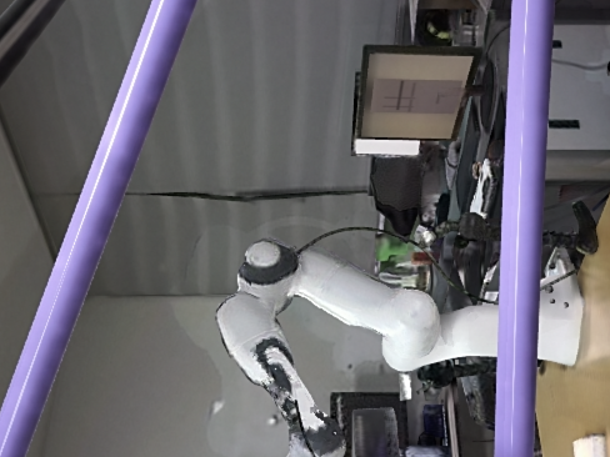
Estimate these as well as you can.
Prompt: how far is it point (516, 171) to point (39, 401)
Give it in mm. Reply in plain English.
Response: The distance is about 91 millimetres.

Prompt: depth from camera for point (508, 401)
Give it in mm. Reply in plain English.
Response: Point (508, 401) sits about 160 millimetres away.

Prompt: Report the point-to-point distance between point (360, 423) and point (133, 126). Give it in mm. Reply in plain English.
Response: My estimate is 63 millimetres.

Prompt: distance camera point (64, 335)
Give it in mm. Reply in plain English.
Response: It's about 158 millimetres away.

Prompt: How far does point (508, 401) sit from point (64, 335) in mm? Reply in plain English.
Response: Close to 78 millimetres.

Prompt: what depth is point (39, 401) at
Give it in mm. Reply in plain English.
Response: Roughly 160 millimetres.

